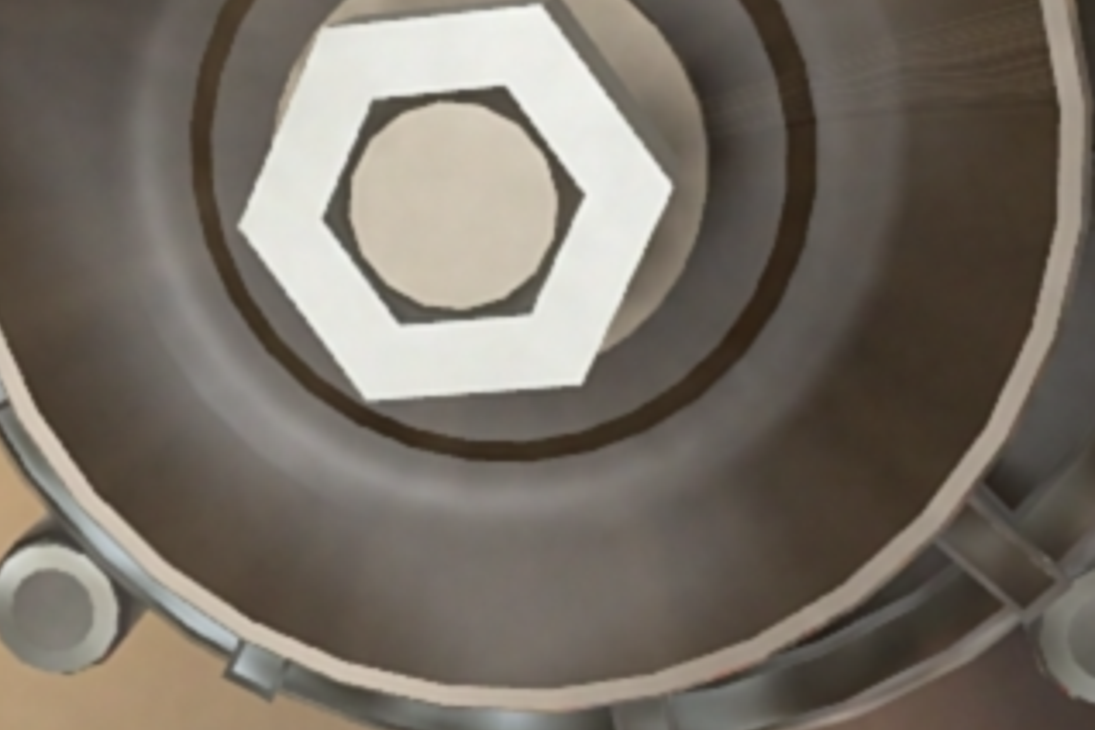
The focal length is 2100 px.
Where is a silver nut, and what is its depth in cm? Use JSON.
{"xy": [342, 105], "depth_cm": 11.9}
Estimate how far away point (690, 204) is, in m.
0.13
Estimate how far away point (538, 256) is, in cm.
11.9
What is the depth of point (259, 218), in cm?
12.1
